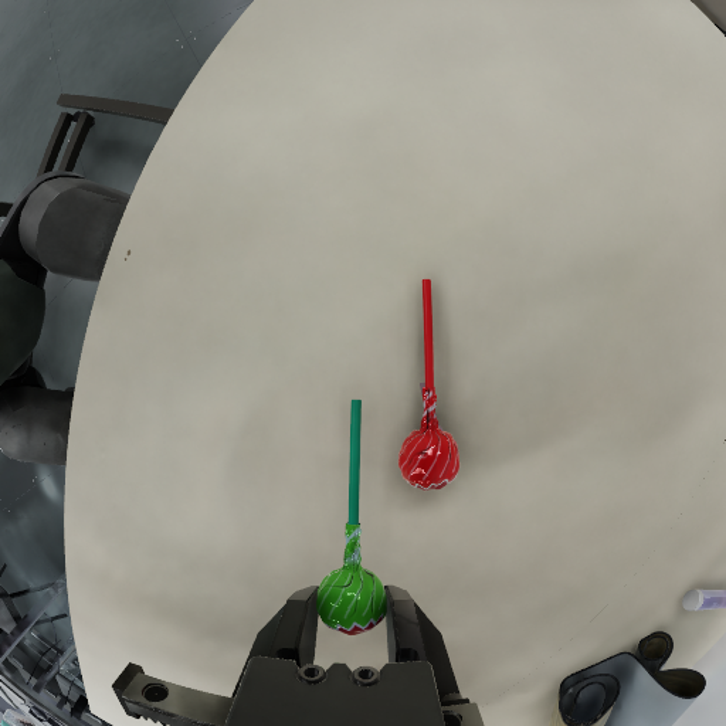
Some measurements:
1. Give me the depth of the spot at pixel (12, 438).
26.1 centimeters
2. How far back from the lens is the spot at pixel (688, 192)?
13.4 centimeters
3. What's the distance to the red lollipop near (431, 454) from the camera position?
14.2 centimeters
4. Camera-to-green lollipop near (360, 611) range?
10.5 centimeters
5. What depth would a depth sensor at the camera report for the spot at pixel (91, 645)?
22.9 centimeters
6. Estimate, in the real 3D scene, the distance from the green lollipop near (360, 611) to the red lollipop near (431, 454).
6.7 centimeters
